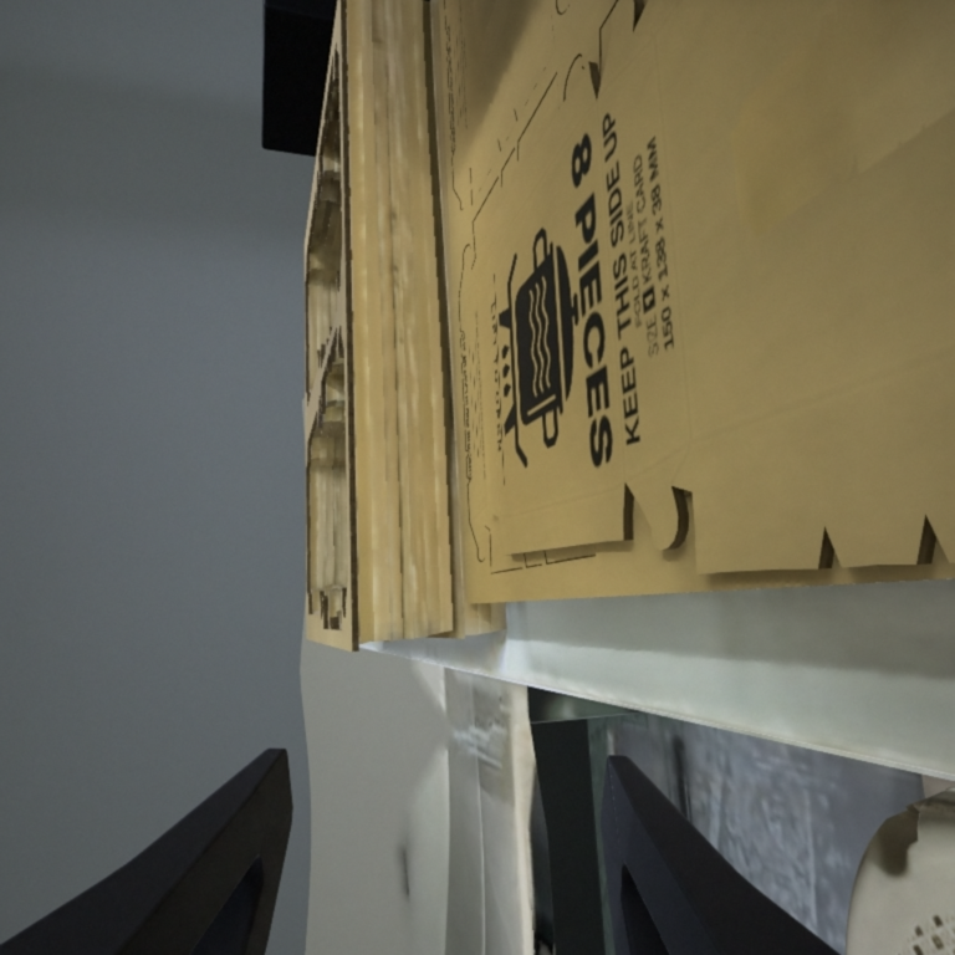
Tell me whether point x=571, y=561 or point x=706, y=561 is closer to the end effector's fingertips. -> Pretty sure it's point x=706, y=561.
How far does the hand have to reach forward to get level with point x=444, y=546? -> Roughly 33.5 centimeters ahead of the tips.
Sideways move to line up with point x=444, y=546, please. -> 2.0 centimeters to the left, approximately.
